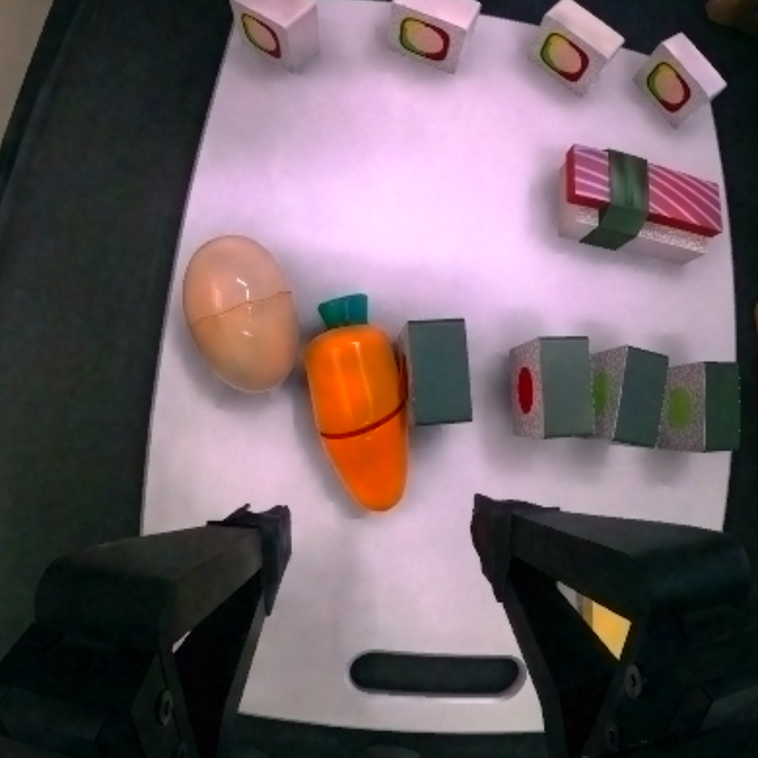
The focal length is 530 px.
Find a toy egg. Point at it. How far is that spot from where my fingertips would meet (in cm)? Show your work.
Where the fingertips would meet: at (379, 515), depth ≈ 13.6 cm
Toy egg: at (230, 275), depth ≈ 17.7 cm
Ahead = object depth − fingertip depth = 17.7 − 13.6 = 4.1 cm
Right of the fingertips ≈ -4.9 cm
Down from the fingertips ≈ -7.0 cm
Distance = √(ahead² + right² + down²) = √(4.1² + (-4.9)² + (-7.0)²) = 9.5 cm
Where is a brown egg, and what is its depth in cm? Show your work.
Pixel: (238, 354)
Edges: (206, 363), (299, 336)
Apparent size = √((299 − 206)² + (363 − 336)²) = 97 px
True size ≈ 3.6 cm
Distance from the camera = focal length × true size ÷ apparent size = 530 × 3.6 ÷ 97 = 19.7 cm
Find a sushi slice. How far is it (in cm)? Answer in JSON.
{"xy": [558, 374], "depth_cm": 17.7}
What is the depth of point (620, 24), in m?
0.252
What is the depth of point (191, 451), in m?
0.210
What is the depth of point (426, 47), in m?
0.223
